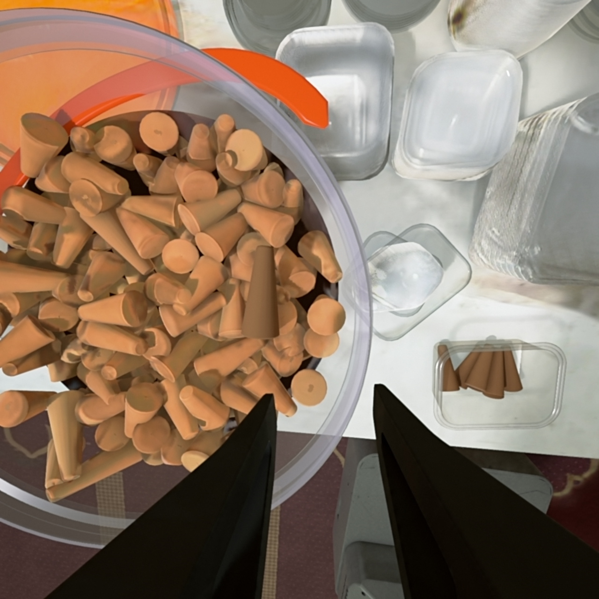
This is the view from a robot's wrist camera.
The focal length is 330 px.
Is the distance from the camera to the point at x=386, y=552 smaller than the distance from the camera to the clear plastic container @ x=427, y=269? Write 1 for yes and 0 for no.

0

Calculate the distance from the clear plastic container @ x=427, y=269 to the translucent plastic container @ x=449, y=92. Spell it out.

Twelve centimetres

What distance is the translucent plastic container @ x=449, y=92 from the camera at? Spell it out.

Twenty-two centimetres

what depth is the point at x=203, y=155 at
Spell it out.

Sixteen centimetres

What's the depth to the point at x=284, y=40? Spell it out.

Twenty-two centimetres

